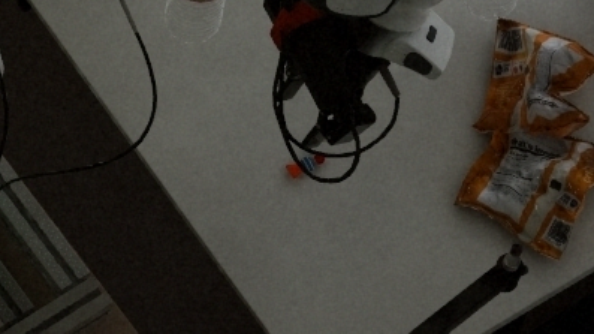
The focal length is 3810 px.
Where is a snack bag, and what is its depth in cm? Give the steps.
Pixel: (531, 199)
Endpoints: (484, 152), (583, 207)
Span in pixels = √((583 - 484)² + (207 - 152)²) = 113 px
Real span ≈ 12.5 cm
Depth = focal length × real span / span in pixels = 3810 × 12.5 / 113 = 421.5 cm
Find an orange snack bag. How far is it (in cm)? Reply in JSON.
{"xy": [531, 86], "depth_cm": 410.4}
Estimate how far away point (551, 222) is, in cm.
406.0
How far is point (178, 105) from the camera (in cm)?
413.1
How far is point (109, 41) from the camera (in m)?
4.166
